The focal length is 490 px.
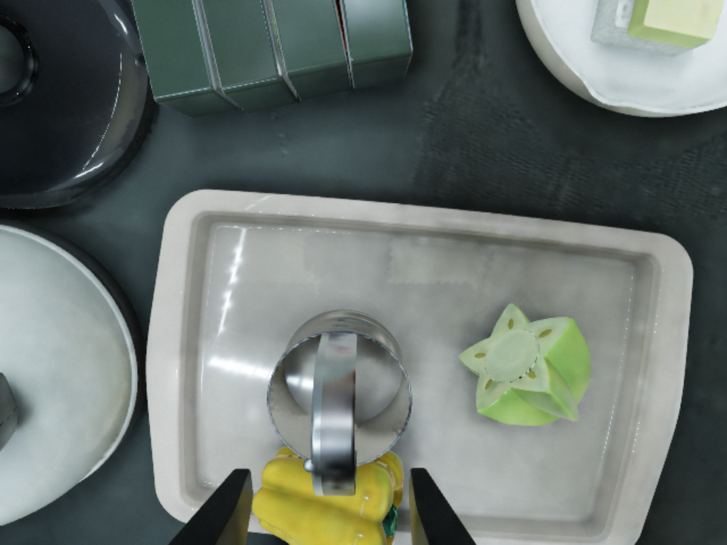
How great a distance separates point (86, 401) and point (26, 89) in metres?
0.120

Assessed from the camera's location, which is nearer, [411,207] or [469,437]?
[411,207]

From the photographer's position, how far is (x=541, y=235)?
19.8 cm

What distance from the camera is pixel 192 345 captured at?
0.213 metres

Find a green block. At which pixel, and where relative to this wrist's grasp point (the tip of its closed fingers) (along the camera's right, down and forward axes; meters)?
(315, 32), offset (-0.007, -0.136, 0.030)

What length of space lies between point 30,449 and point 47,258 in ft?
0.229

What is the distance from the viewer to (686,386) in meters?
0.222

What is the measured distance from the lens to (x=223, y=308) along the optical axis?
0.214 metres

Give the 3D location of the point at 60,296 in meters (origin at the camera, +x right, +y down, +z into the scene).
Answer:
(-0.111, 0.009, 0.181)

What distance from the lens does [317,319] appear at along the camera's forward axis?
204 millimetres

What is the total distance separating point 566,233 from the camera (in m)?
0.198

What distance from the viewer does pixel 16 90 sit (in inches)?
7.32

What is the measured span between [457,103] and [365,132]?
0.040 m

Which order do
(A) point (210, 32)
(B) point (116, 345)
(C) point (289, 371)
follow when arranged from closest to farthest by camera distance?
(A) point (210, 32), (B) point (116, 345), (C) point (289, 371)

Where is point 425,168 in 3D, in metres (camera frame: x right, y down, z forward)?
(0.026, -0.044, 0.208)

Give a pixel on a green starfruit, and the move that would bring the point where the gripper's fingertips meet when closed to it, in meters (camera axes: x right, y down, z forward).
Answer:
(541, 359), offset (0.074, -0.025, 0.047)

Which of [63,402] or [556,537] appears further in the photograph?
[556,537]

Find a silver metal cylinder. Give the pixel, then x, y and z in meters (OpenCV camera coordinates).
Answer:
(343, 438), at (-0.006, 0.048, 0.143)

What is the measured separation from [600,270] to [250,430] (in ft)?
0.555

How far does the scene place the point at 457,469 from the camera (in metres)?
0.225
